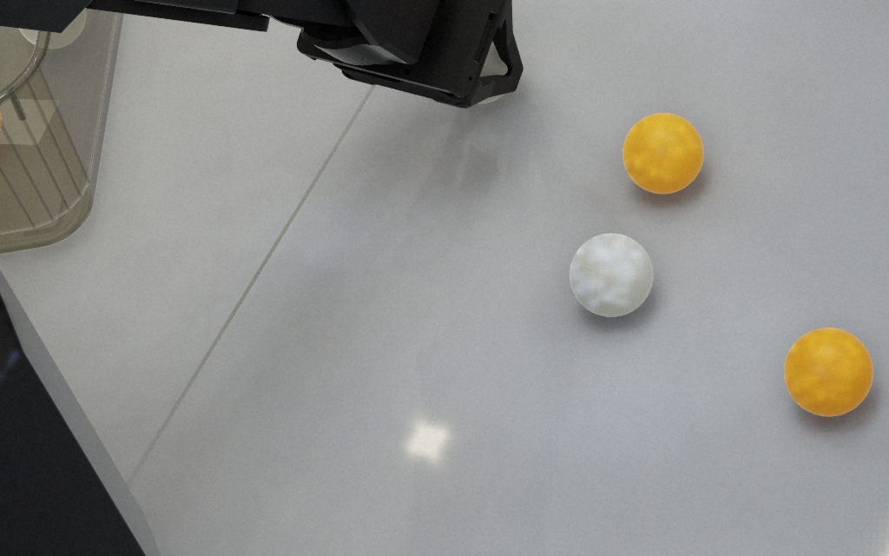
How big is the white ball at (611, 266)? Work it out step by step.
True span ~ 4.0 cm
Edges: (611, 233), (611, 317)
Span in pixels = 317 - 233 = 84 px
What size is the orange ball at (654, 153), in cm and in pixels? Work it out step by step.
True span ~ 4.1 cm
Edges: (622, 153), (704, 153)
Span in pixels = 704 - 622 = 82 px
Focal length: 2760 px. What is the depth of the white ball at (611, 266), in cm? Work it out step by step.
Distance from the camera = focal length * true span / span in pixels = 2760 * 4.0 / 84 = 131.4 cm
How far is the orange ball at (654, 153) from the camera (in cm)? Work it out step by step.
Distance from the camera = focal length * true span / span in pixels = 2760 * 4.1 / 82 = 138.0 cm
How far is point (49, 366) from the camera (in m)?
1.180
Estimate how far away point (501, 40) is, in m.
1.433
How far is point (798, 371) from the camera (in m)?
1.251
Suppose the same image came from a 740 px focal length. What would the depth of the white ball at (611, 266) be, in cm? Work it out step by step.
Distance from the camera = focal length * true span / span in pixels = 740 * 4.0 / 84 = 35.2 cm
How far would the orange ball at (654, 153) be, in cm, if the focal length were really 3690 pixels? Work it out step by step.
Distance from the camera = focal length * true span / span in pixels = 3690 * 4.1 / 82 = 184.5 cm
